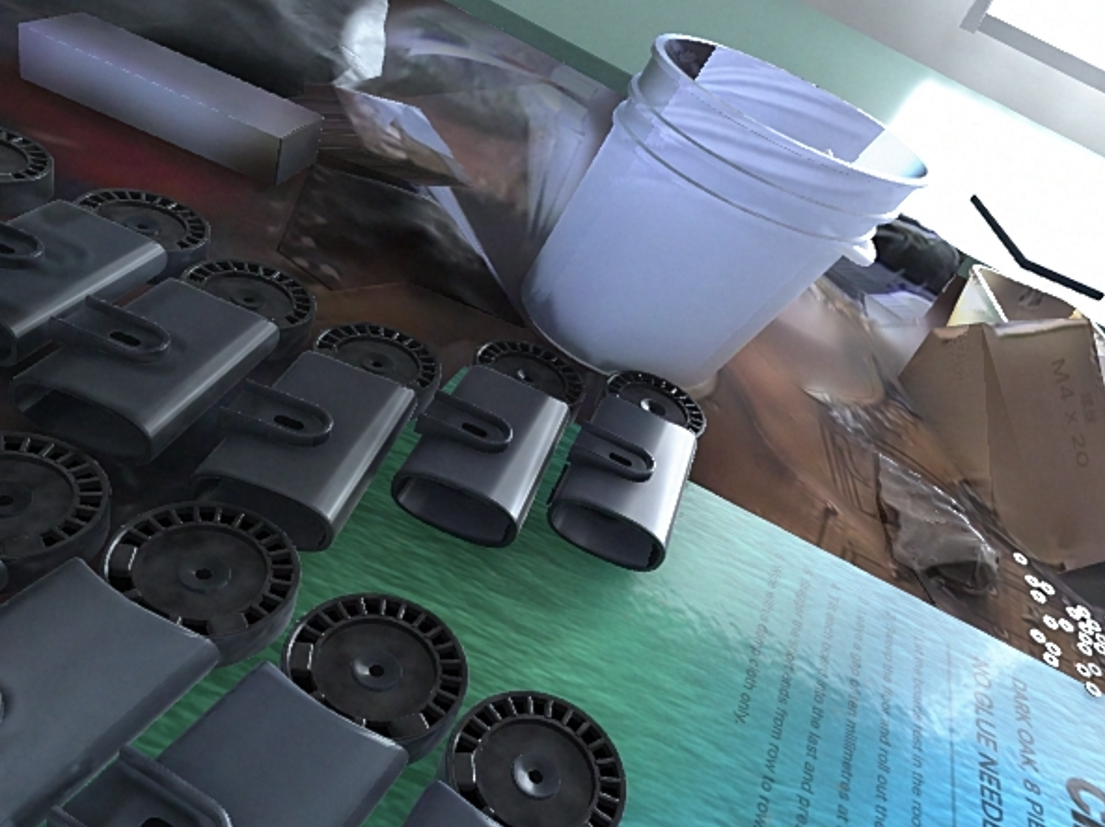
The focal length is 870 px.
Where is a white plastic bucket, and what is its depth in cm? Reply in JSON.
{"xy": [744, 215], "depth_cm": 45.5}
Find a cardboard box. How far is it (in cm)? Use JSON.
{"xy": [984, 393], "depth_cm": 61.7}
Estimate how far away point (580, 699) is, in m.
0.353
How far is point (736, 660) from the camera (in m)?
0.403
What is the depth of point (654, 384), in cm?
53.3
